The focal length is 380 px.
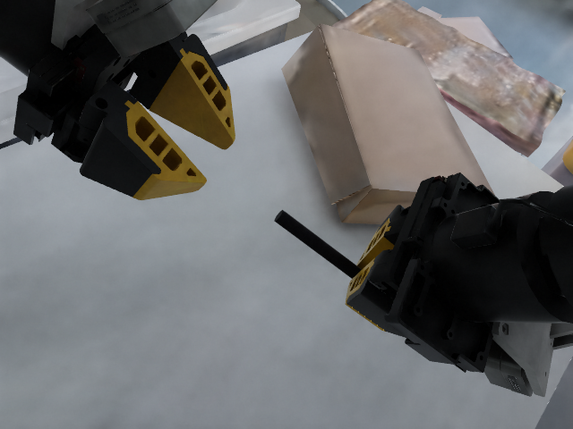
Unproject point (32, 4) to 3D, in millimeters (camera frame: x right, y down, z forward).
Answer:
(-124, -103, 189)

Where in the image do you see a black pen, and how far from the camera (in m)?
(310, 238), 0.269 m

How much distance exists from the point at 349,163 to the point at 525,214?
0.283 meters

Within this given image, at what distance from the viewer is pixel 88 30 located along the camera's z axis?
7.82 inches

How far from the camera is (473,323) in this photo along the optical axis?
201mm

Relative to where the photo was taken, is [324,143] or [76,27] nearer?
[76,27]

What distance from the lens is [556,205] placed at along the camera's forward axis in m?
0.147

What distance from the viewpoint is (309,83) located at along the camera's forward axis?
1.717 feet

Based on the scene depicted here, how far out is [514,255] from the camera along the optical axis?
6.07 inches

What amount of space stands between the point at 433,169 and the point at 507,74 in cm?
55.8

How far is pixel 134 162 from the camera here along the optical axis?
0.664 feet

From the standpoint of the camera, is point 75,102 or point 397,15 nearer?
point 75,102

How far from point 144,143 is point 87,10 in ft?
0.213

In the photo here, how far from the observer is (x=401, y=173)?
17.09 inches

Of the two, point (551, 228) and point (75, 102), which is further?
point (75, 102)

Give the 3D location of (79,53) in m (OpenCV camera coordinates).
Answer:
(-0.102, -0.079, 0.189)

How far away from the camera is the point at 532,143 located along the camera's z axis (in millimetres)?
724

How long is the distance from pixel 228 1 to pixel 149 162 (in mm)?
604
